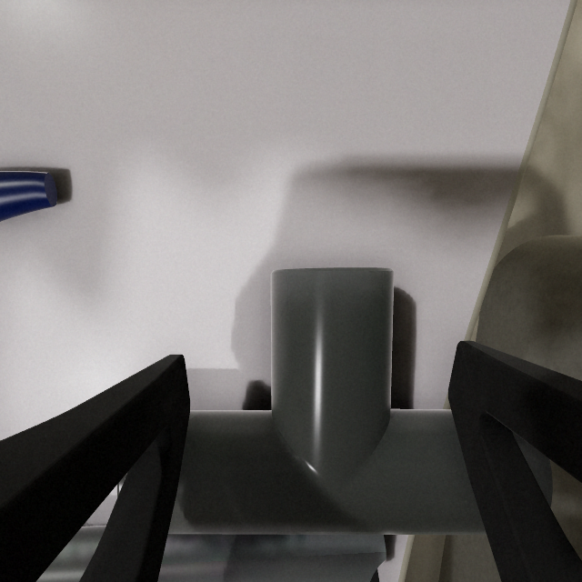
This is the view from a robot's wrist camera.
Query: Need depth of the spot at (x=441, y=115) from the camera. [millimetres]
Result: About 107 mm
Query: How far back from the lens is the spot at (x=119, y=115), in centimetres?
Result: About 10.6 cm
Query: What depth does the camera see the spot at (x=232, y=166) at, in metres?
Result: About 0.108 m
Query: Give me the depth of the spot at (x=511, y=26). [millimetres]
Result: About 104 mm
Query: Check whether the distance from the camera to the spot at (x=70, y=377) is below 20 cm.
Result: Yep
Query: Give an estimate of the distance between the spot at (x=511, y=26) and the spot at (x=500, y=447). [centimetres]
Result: About 9.4 cm
